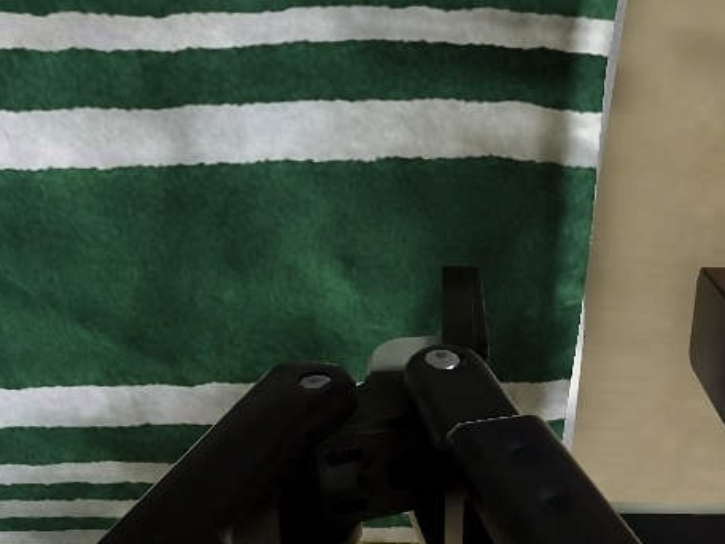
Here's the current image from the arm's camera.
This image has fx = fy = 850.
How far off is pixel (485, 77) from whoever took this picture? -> 16.1 centimetres.
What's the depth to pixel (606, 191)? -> 17.8 centimetres.
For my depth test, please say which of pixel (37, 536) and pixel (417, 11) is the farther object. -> Pixel (37, 536).
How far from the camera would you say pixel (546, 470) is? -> 9.0 centimetres.
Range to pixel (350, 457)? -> 11.7 centimetres.
